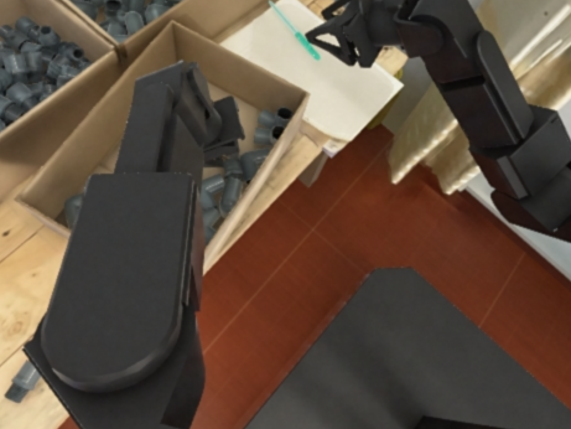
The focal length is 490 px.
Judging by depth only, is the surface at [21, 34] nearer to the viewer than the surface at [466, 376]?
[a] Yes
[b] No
a
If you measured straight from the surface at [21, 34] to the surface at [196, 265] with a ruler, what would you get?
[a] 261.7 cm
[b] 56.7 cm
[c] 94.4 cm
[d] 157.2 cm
b
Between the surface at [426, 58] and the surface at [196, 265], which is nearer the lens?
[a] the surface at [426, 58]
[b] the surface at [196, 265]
b
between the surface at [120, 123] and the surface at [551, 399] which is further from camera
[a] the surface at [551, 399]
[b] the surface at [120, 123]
a
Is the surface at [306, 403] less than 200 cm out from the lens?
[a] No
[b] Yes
b
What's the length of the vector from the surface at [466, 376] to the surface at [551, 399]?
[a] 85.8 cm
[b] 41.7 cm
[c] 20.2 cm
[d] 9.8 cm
c
